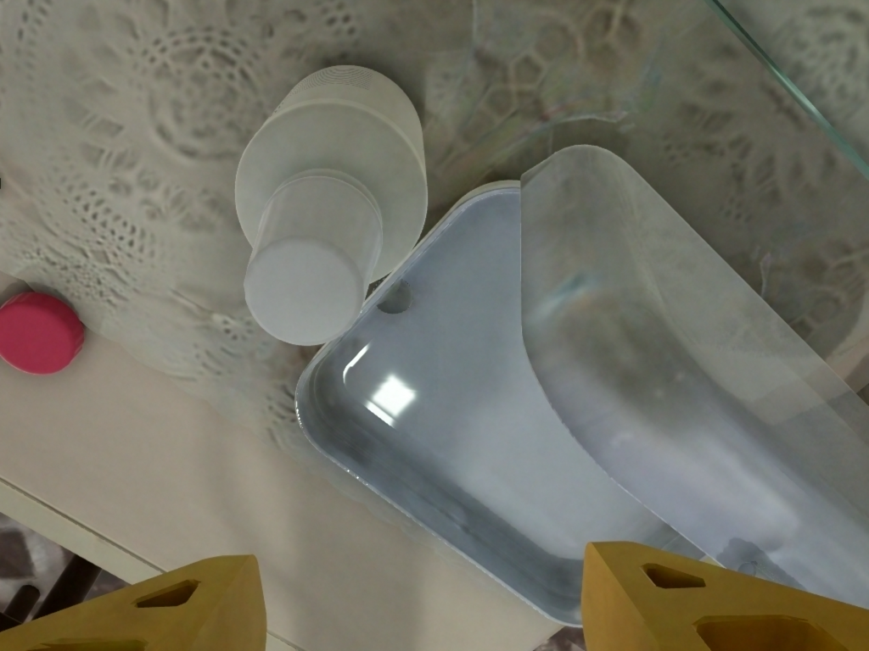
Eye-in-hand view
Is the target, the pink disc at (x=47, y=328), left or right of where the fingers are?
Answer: left
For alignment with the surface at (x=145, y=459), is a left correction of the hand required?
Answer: yes
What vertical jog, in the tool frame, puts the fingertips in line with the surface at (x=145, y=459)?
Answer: down: 10.8 cm
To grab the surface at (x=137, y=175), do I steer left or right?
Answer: left
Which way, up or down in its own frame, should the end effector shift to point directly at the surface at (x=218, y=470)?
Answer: down
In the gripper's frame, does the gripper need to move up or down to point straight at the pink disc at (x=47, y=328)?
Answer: down
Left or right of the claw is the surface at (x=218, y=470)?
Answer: left
